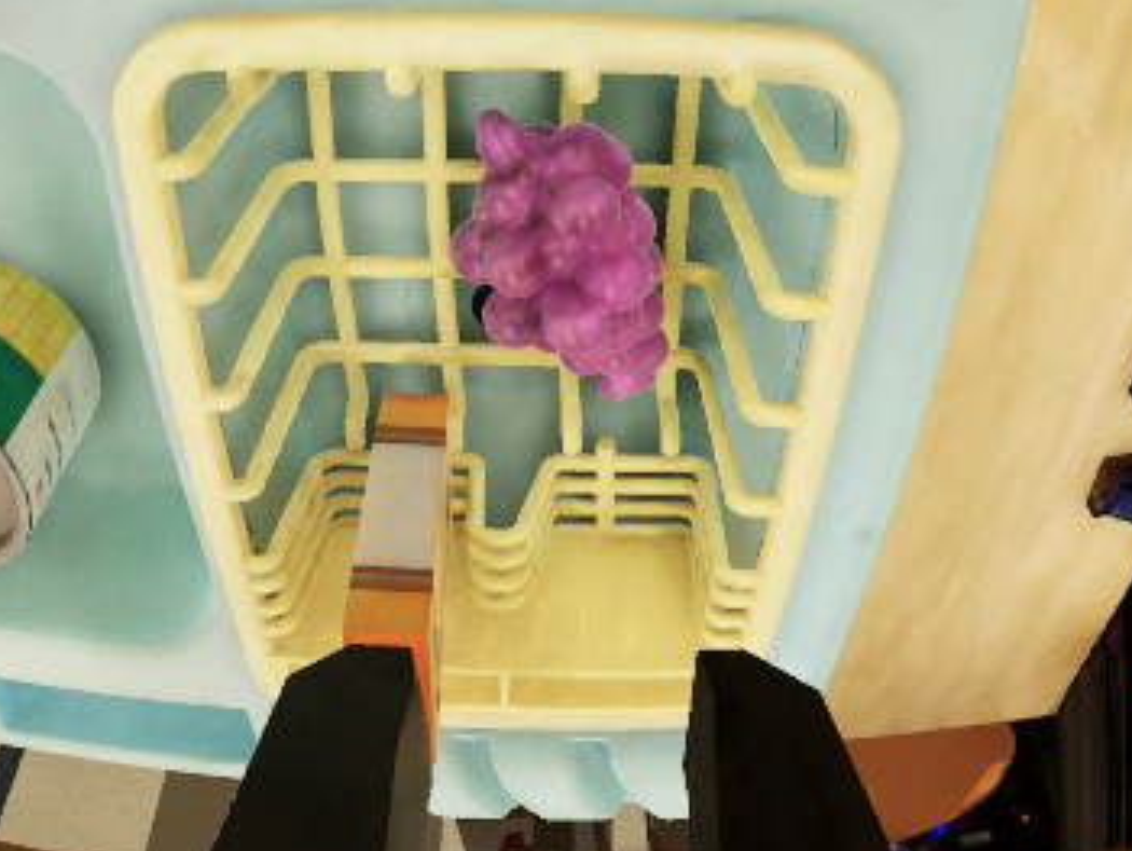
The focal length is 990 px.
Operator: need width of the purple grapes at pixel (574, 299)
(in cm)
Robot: Around 4.2 centimetres, I'd say.
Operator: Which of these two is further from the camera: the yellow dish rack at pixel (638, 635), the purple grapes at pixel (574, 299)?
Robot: The yellow dish rack sits farther back.
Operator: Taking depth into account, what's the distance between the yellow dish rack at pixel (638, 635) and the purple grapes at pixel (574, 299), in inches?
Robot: They're about 3.8 inches apart.
